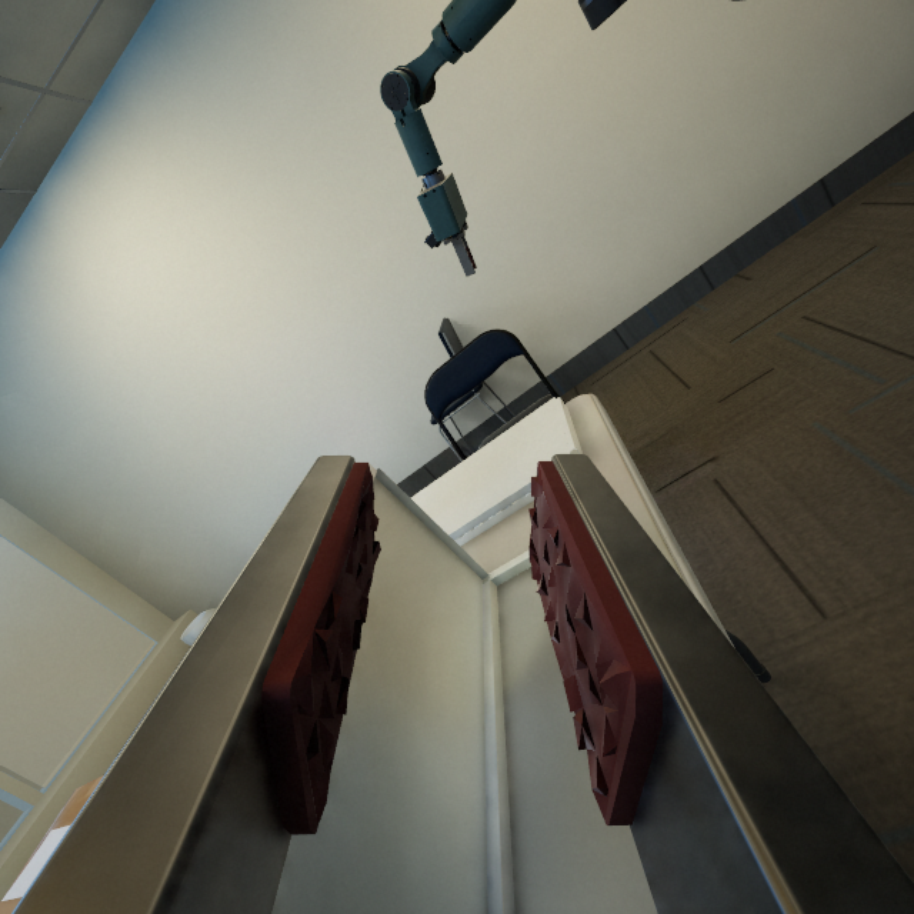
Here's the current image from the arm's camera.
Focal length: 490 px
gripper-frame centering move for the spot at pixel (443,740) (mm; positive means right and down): -6, 358
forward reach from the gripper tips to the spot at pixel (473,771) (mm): 223
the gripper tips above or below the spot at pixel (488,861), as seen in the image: above
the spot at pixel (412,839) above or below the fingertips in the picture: below
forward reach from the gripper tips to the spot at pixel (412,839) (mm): 146
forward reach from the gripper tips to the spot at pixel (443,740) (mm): 230
